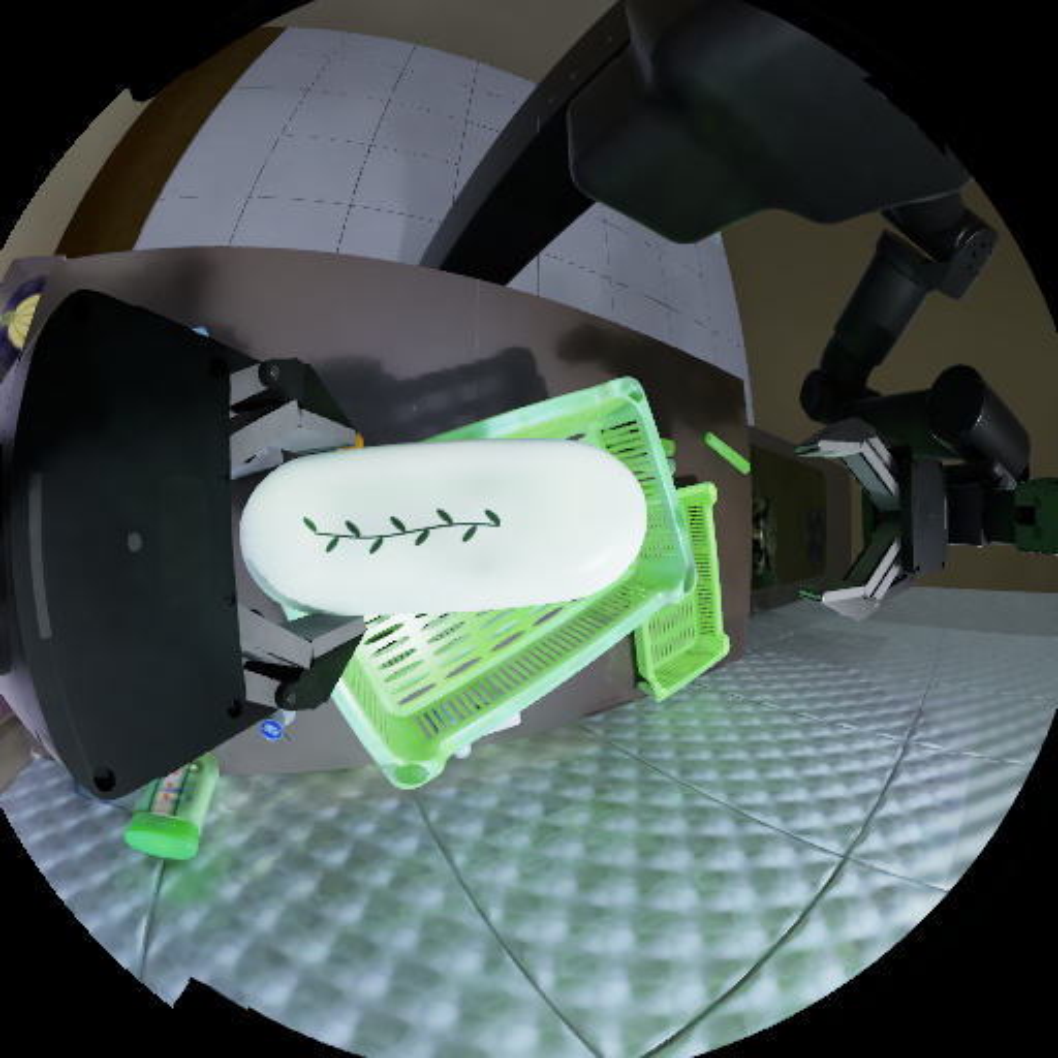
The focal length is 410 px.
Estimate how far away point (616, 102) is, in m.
0.21
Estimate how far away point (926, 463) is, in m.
0.18
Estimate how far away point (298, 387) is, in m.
0.11
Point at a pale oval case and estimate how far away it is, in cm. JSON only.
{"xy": [470, 515], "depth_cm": 13.9}
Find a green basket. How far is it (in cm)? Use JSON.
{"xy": [699, 664], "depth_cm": 61.1}
